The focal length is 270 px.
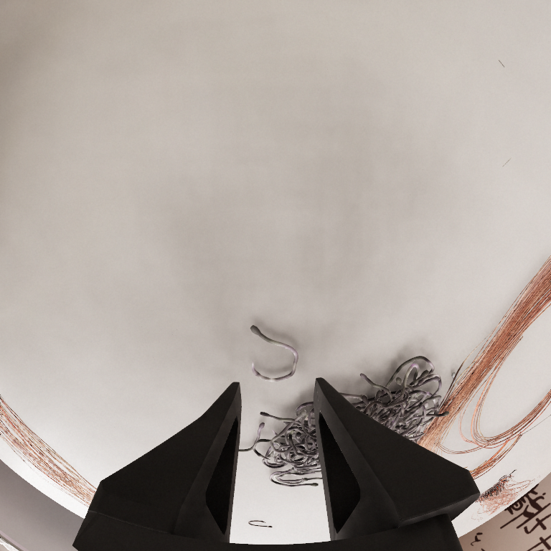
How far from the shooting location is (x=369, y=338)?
114mm

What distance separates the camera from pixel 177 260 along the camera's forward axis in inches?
3.99

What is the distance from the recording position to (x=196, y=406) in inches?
5.04

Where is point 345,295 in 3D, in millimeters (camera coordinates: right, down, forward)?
(28, 8, 107)

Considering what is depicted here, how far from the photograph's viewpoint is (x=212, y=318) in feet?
0.361

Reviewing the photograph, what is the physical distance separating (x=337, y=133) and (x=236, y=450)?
0.411 feet

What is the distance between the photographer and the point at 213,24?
0.228 feet

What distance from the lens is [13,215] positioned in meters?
0.092

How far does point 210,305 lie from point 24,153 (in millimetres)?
125

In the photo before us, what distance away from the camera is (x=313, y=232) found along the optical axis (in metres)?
0.098

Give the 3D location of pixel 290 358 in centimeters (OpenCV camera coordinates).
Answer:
(0.7, 3.7, 11.7)

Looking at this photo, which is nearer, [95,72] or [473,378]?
[95,72]

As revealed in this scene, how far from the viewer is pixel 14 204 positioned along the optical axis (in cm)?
9.0

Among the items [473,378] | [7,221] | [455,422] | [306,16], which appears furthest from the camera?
[455,422]

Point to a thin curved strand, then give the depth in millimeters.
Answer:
(257, 332), 107 millimeters

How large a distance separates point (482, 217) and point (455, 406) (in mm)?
109

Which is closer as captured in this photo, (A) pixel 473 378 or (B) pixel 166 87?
(B) pixel 166 87

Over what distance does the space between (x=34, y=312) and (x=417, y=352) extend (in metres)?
0.211
